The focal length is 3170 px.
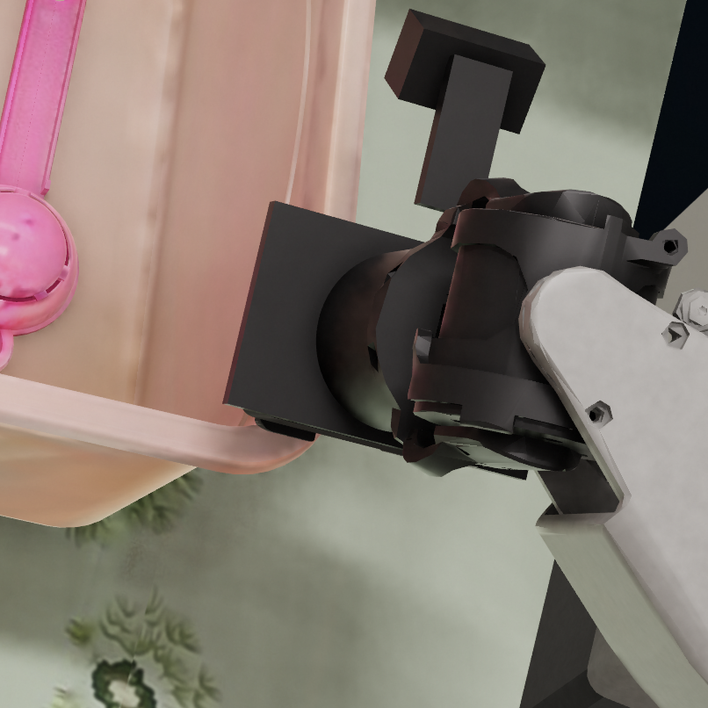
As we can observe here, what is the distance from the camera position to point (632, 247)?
859 millimetres

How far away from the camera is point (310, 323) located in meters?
0.987

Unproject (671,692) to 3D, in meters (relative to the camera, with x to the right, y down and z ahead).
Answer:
(0.089, 0.095, 0.891)

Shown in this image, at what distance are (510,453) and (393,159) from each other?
1.680 feet

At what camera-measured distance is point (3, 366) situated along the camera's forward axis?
47.54 inches

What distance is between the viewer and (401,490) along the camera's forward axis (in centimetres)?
129.9

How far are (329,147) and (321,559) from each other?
0.231m

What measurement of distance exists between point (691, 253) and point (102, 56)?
1.110m

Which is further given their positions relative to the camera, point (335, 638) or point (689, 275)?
point (689, 275)

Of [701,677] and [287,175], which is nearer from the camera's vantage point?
[701,677]

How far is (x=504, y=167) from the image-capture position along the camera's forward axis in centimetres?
138.1

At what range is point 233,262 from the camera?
1163 millimetres

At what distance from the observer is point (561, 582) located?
146.0 cm

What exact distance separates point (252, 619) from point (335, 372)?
11.66 inches

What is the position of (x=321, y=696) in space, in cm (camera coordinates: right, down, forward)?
(-1.3, 13.5, 125.0)

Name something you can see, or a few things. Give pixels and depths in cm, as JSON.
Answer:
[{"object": "pink egg separator", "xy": [13, 232], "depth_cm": 120.2}]

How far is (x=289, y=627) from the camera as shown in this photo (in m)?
1.256

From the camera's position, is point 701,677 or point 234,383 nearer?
point 701,677
